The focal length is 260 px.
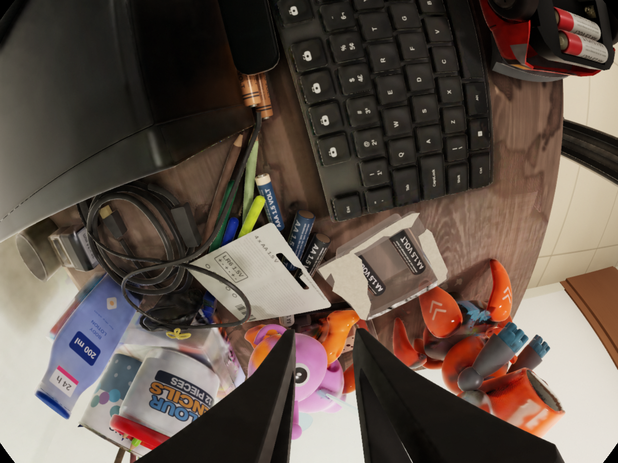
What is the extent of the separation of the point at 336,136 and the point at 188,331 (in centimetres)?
21.9

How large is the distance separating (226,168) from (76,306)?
9.18 inches

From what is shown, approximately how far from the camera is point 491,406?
0.104 metres

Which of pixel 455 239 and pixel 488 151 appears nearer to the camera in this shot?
pixel 488 151

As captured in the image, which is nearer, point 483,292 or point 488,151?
point 488,151

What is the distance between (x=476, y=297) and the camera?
0.749ft

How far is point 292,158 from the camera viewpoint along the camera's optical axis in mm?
171

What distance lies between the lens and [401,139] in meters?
0.138

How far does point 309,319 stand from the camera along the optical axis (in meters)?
0.243

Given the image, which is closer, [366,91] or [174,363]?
[366,91]

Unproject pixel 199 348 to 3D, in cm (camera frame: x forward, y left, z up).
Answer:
(20.1, 9.8, -10.5)

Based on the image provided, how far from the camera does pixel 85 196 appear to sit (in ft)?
0.252

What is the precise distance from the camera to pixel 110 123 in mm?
61

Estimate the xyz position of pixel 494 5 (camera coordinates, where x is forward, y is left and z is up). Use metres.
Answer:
(0.077, -0.104, 0.127)

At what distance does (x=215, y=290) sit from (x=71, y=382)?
0.552 ft

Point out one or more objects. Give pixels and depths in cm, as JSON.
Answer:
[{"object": "blue lotion bottle", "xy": [70, 377], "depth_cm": 12.5}, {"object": "copper battery", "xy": [250, 90], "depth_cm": 13.1}, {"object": "black cable", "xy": [166, 263], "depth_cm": 14.3}, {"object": "orange robot toy", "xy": [473, 371], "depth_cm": 12.6}, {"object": "white cardboard card", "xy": [267, 297], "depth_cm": 21.2}]

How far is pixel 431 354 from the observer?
20.1 centimetres

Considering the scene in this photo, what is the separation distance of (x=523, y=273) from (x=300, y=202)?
25.0cm
